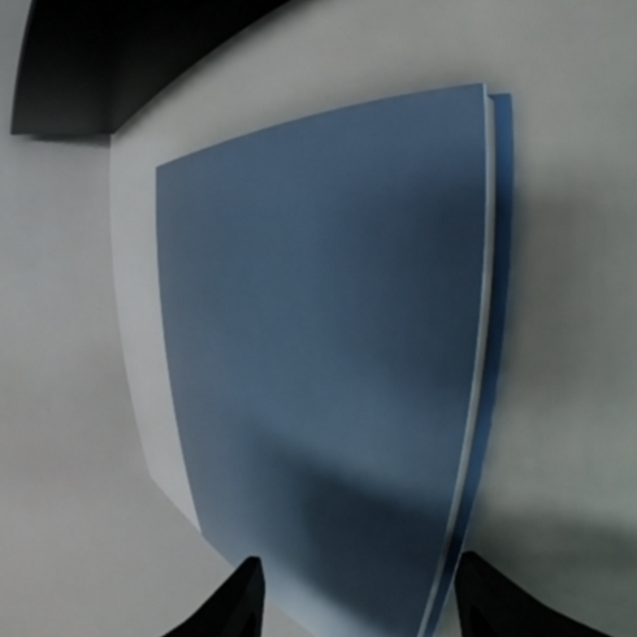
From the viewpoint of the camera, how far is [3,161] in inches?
7.38

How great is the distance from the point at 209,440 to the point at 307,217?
112 millimetres

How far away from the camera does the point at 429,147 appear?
0.07m

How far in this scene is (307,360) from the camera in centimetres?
10.4

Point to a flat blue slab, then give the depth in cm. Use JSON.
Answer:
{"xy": [373, 274], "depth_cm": 8.3}

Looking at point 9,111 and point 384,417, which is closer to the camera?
point 384,417

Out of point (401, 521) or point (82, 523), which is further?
point (82, 523)

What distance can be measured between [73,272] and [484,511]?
0.28 metres

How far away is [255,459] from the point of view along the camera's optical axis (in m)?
0.14

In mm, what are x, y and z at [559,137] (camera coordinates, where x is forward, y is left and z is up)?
(59, -46, 35)

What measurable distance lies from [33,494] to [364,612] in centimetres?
27.1

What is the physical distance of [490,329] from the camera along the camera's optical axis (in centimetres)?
7.6

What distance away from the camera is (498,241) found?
0.234 feet

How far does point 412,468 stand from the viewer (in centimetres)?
8.5

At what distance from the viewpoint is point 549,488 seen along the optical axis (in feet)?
0.24

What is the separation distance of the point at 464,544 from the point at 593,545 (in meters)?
0.04

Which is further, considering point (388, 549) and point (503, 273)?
point (388, 549)

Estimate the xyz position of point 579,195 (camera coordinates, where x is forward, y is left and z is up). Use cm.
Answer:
(5.9, -4.9, 2.3)
